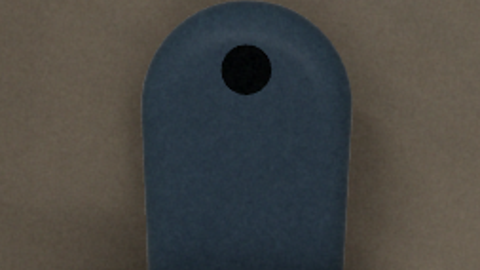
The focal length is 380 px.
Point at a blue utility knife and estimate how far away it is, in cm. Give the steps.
Location: (230, 189)
Opposite edges: (144, 186), (348, 186)
Size in pixels = 348 - 144 = 204 px
Actual size: about 2.8 cm
Depth = focal length * actual size / size in pixels = 380 * 2.8 / 204 = 5.2 cm
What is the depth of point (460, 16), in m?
0.078
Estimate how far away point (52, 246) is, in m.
0.087
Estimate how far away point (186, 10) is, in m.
0.077
